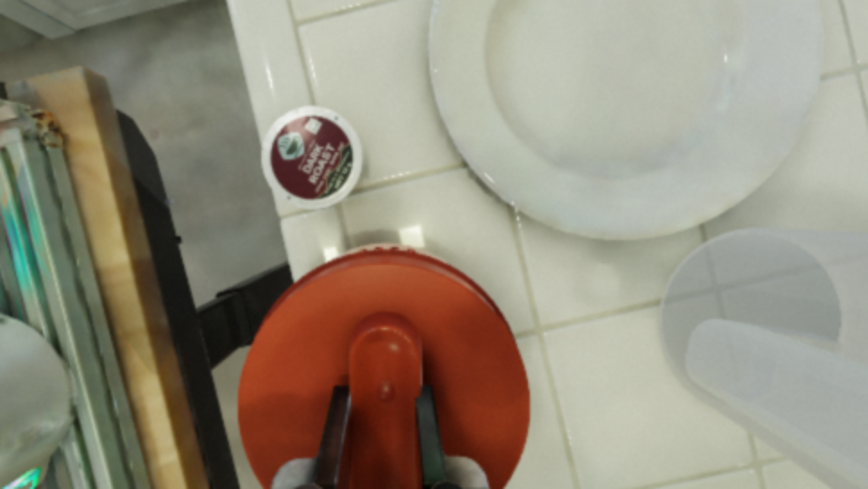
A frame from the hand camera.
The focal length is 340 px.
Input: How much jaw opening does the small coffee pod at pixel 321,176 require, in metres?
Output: ~0.050 m.
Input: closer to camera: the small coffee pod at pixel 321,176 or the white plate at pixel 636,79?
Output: The small coffee pod.
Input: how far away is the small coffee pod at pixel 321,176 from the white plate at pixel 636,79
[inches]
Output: ~7.5 in.
